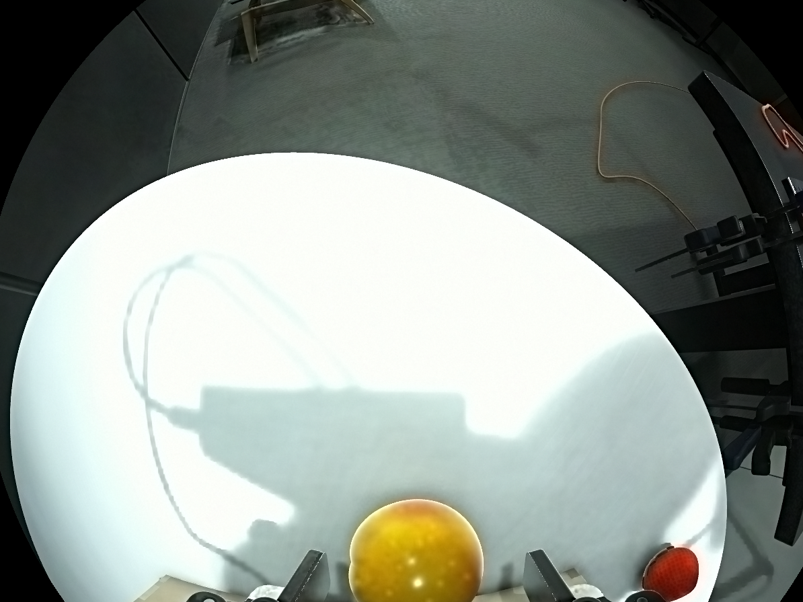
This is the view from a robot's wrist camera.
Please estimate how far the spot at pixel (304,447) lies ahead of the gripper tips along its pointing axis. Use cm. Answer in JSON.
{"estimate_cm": 2.1}

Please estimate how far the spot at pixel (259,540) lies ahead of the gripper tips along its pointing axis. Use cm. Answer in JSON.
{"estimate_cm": 2.0}

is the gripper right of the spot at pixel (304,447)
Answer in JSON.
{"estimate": true}

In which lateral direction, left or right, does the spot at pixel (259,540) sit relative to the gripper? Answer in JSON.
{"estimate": "left"}

